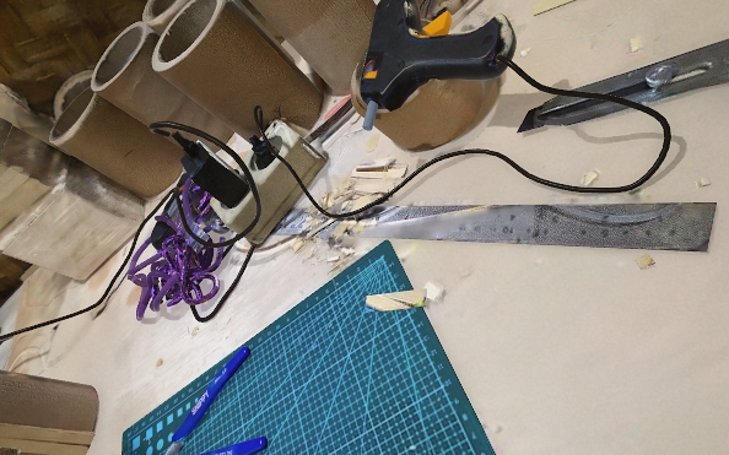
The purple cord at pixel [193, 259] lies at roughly 415 millimetres from the camera.
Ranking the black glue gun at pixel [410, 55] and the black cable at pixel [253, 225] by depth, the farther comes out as the black cable.
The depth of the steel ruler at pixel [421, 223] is 323 millimetres.
